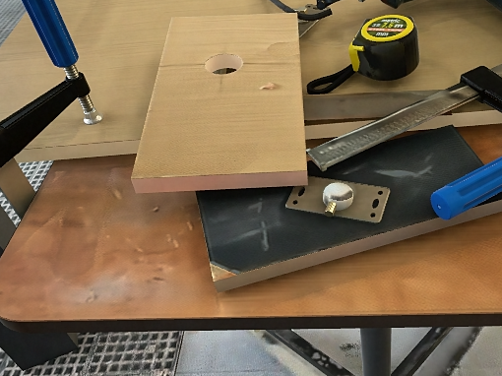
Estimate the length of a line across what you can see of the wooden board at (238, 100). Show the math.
Real span ≈ 14.3 cm
Opposite edges: (148, 105), (302, 98)
Span in pixels = sqrt((302 - 148)^2 + (105 - 98)^2) = 154 px
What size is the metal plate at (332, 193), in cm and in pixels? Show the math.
Real span ≈ 8.1 cm
Opposite edges: (291, 191), (385, 206)
Span in pixels = sqrt((385 - 291)^2 + (206 - 191)^2) = 95 px
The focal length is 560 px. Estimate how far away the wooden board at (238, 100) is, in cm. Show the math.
Distance from the camera = focal length * real span / span in pixels = 560 * 14.3 / 154 = 52.0 cm
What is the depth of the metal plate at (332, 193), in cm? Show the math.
Distance from the camera = focal length * real span / span in pixels = 560 * 8.1 / 95 = 47.7 cm
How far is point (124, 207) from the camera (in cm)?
51.0
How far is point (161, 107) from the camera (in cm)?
52.1
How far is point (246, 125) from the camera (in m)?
0.502
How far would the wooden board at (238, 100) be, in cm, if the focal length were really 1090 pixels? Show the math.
Distance from the camera = focal length * real span / span in pixels = 1090 * 14.3 / 154 = 101.2 cm
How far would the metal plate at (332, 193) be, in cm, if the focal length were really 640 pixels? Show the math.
Distance from the camera = focal length * real span / span in pixels = 640 * 8.1 / 95 = 54.6 cm
